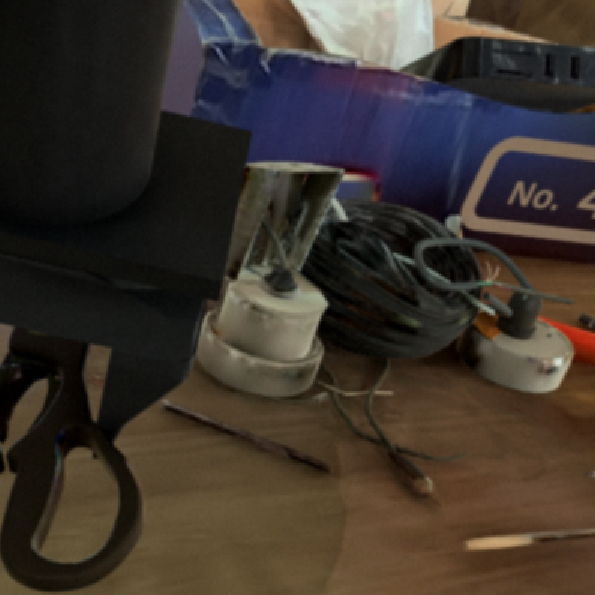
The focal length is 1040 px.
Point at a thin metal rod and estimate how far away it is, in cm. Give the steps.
Pixel: (281, 447)
Edges: (162, 403), (332, 468)
Span in the image = √((332 − 162)² + (468 − 403)²) = 182 px
Physical span ≈ 7.6 cm
Distance from the camera = focal length × physical span ÷ span in the image = 1040 × 7.6 ÷ 182 = 43.4 cm
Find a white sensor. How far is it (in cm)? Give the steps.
Pixel: (248, 325)
Edges: (249, 394), (306, 163)
Span in the image = √((306 − 249)² + (394 − 163)²) = 238 px
Physical span ≈ 10.2 cm
Distance from the camera = focal length × physical span ÷ span in the image = 1040 × 10.2 ÷ 238 = 44.6 cm
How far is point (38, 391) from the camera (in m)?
0.428
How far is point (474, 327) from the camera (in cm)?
52.7
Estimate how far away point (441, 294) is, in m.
0.514
